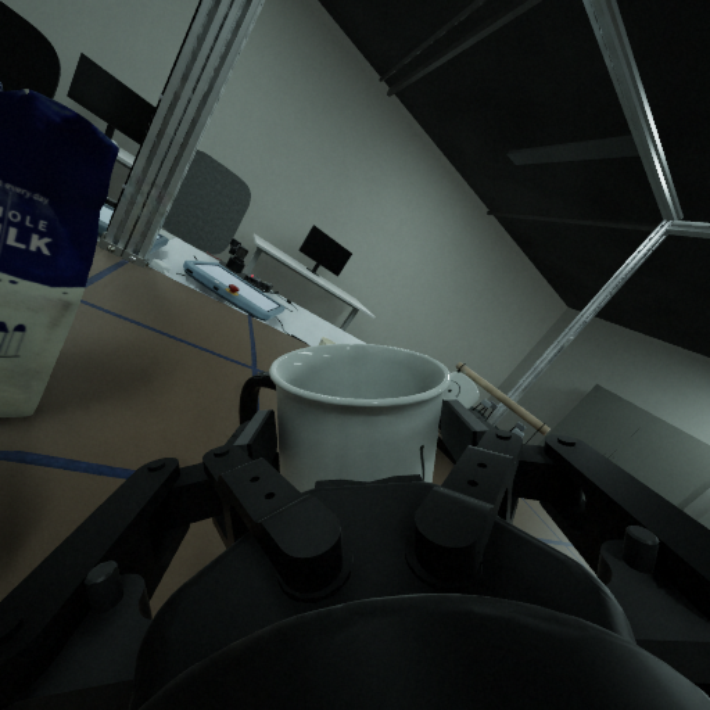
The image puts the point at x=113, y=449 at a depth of 230 millimetres.
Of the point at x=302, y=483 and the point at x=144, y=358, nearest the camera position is the point at x=302, y=483.
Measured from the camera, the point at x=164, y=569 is 83 millimetres away.
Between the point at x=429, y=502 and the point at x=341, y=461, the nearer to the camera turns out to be the point at x=429, y=502.
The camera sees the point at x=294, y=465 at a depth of 130 millimetres.
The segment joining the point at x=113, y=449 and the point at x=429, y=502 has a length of 270 millimetres.
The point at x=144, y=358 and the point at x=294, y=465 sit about 308 millimetres from each other.
